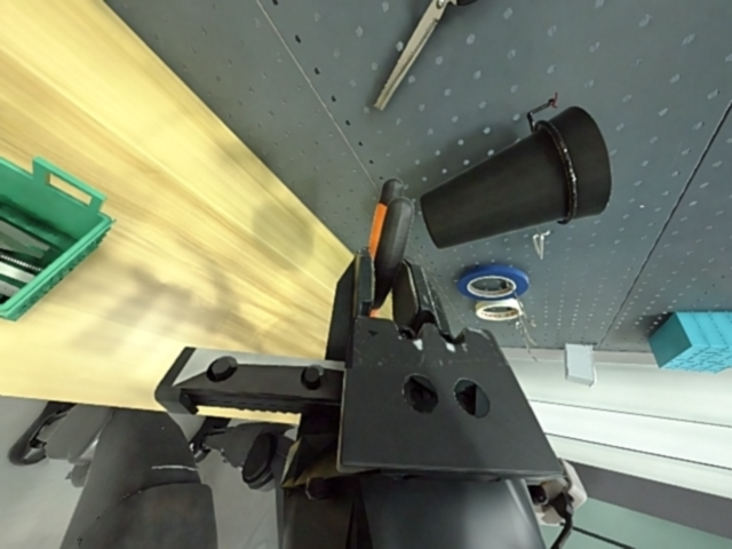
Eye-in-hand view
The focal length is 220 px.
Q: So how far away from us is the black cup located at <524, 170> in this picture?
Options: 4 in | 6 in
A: 6 in
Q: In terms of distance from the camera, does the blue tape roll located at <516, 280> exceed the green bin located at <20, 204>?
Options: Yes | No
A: Yes
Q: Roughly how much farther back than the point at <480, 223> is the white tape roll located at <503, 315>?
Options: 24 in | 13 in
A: 13 in
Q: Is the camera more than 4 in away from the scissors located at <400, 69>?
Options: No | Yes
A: Yes
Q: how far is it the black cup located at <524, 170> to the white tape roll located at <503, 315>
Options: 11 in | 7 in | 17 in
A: 17 in
